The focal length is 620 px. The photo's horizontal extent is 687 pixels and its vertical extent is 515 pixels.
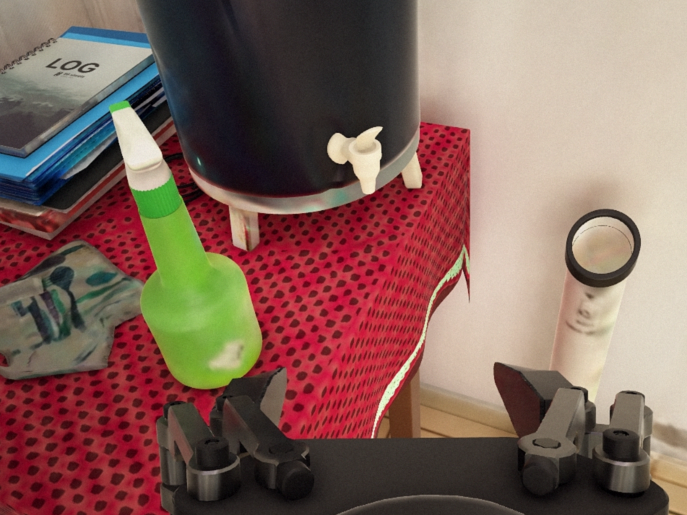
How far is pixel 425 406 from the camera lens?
133.3 centimetres

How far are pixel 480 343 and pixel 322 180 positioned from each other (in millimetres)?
670

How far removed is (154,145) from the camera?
0.382m

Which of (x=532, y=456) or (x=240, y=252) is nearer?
(x=532, y=456)

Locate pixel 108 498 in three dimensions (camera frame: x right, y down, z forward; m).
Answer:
(-0.169, 0.174, 0.448)

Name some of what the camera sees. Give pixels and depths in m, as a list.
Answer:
- blue folder [10,165]: 0.641 m
- white tube [605,269]: 0.818 m
- grey spiral notebook [40,110]: 0.697 m
- green spray bottle [174,304]: 0.458 m

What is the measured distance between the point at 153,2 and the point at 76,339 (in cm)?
29.6

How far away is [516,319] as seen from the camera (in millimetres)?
1049

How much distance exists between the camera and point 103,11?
0.969 m

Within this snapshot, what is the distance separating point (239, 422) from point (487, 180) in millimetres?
792

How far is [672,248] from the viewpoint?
832mm

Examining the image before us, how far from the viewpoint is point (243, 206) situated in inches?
23.26

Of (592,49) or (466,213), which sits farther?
(466,213)

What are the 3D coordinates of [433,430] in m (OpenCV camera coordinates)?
(0.189, 0.361, 1.291)

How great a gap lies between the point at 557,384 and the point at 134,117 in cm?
32.6

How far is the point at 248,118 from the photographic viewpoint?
0.506 metres

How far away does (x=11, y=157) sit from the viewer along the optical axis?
0.653m

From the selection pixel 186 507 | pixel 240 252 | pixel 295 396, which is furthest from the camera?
pixel 240 252
